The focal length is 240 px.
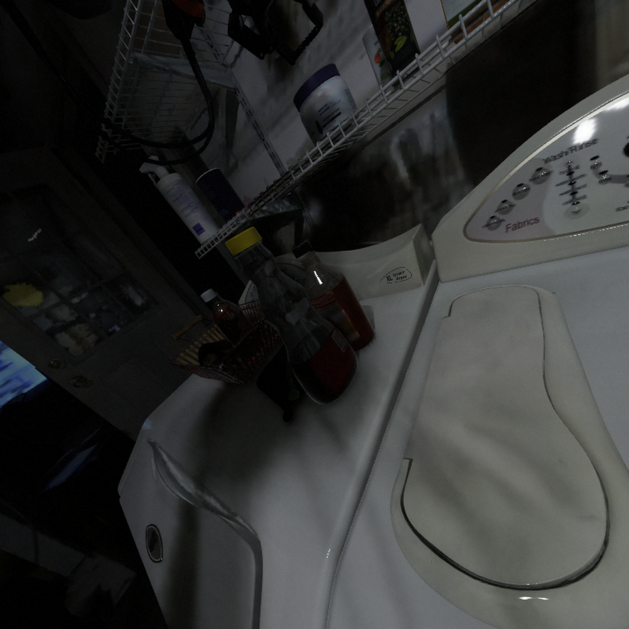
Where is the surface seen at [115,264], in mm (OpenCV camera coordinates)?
(-1311, -326, 1564)

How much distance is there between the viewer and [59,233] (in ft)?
4.602

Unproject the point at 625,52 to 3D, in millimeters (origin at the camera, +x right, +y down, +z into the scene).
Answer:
(535, -451, 410)

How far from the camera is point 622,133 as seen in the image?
0.265 metres

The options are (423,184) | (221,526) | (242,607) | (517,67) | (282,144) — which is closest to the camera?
(242,607)

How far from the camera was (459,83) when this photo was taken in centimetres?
51.8

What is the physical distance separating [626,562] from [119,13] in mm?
1478

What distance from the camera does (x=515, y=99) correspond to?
0.496 m

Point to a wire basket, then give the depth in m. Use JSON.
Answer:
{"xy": [231, 366], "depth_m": 0.461}

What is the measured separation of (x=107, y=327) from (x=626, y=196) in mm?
2080

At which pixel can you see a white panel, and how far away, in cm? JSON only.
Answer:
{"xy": [471, 487], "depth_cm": 16.8}

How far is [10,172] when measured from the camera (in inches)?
51.22

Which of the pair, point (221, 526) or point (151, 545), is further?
point (151, 545)

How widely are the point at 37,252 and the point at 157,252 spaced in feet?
1.917

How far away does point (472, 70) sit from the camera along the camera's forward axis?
49.8 cm

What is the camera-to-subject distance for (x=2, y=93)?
122.3cm

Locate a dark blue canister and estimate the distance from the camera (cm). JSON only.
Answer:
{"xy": [228, 204], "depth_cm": 68.6}

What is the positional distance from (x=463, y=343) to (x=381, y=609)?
23.7 centimetres

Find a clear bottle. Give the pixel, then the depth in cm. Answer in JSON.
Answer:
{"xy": [306, 346], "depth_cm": 30.3}

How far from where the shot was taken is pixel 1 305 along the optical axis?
1.218m

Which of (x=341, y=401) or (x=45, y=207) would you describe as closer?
(x=341, y=401)
